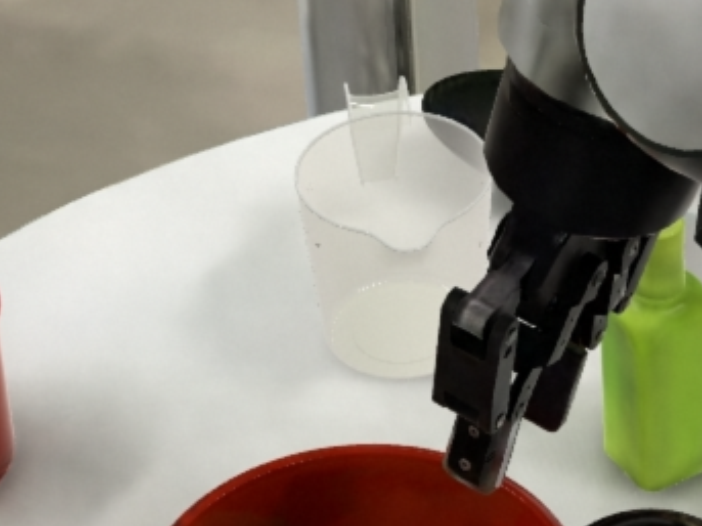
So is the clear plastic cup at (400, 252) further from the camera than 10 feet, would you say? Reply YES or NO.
NO

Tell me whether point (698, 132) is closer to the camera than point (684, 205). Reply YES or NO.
YES

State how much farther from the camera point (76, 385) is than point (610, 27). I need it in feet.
approximately 1.6 feet

